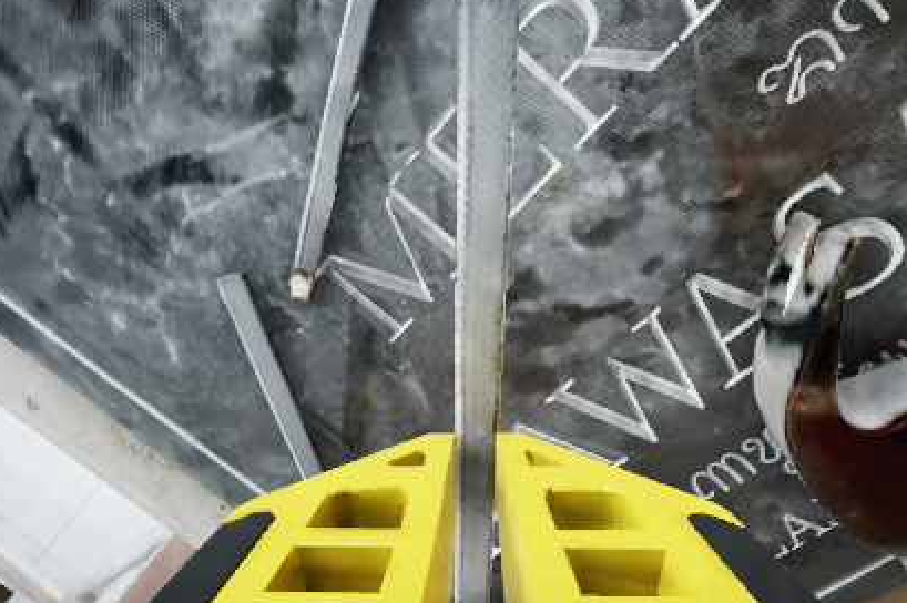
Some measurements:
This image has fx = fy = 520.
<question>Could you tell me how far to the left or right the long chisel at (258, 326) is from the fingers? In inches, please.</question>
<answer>2.6in to the left</answer>
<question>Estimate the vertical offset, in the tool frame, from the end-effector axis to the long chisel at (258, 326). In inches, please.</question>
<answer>0.6in down</answer>
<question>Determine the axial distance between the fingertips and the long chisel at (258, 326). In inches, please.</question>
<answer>2.7in</answer>
